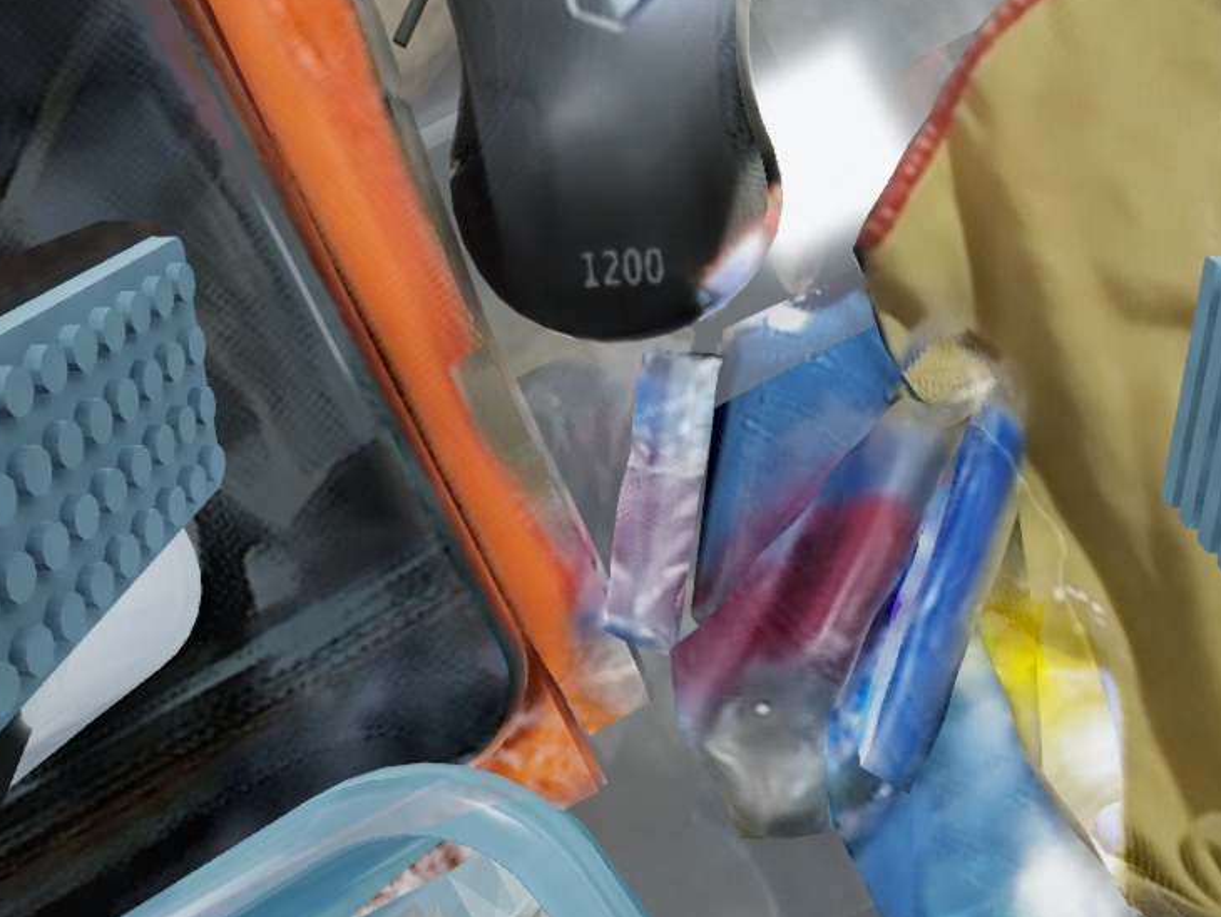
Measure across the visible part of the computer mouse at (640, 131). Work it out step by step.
Actual size ≈ 6.6 cm
Edge pixels: (452, 144), (764, 124)
Apparent size = √((764 − 452)² + (144 − 124)²) = 313 px
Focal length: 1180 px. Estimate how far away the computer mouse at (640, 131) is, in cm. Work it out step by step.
Depth = focal length × actual size / apparent size = 1180 × 6.6 / 313 = 24.9 cm
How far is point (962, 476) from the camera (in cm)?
24.0
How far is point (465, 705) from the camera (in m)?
0.215
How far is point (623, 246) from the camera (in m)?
0.238
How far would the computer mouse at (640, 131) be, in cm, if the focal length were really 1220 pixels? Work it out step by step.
Depth = focal length × actual size / apparent size = 1220 × 6.6 / 313 = 25.7 cm
